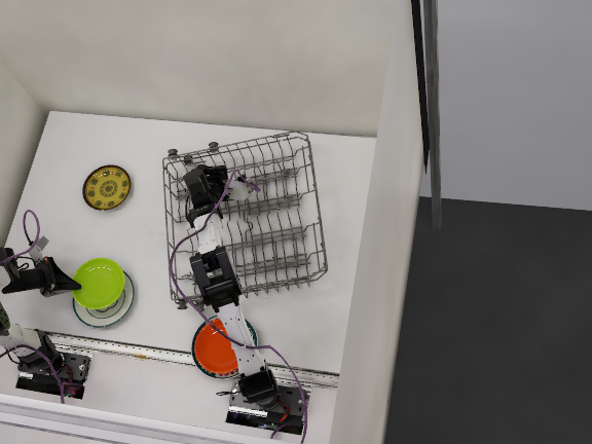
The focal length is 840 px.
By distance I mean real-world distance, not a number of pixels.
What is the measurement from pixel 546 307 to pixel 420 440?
2.101 feet

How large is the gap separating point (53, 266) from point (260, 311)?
59.0 centimetres

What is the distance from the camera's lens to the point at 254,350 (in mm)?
2040

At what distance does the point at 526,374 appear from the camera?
285.6 cm

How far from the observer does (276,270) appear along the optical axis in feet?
7.663

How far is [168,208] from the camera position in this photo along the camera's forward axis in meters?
2.472

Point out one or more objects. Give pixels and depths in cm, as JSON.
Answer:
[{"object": "yellow plate", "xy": [109, 192], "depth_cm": 252.0}, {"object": "green plate", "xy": [105, 286], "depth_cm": 235.8}, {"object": "dish rack", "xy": [215, 147], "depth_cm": 241.4}]

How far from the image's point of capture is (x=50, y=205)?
2.543m

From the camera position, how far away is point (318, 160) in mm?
2453

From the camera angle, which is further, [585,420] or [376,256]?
[585,420]

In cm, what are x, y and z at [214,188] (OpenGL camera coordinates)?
(-22.1, 9.1, -227.4)

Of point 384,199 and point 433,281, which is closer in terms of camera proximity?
point 384,199

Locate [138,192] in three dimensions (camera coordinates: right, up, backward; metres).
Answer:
(-0.472, 0.088, -2.510)

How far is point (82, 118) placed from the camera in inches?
104.38

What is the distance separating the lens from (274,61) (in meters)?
2.196

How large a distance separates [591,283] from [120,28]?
1.826m

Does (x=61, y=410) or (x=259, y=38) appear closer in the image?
(x=61, y=410)

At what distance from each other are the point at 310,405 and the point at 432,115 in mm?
882
